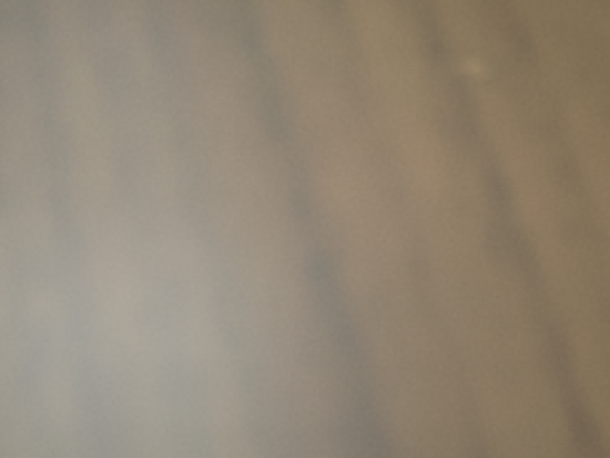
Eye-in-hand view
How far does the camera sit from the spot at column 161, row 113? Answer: 10.3 cm
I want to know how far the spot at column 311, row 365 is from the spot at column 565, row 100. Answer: 2.8 cm
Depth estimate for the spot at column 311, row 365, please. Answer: 9.3 cm
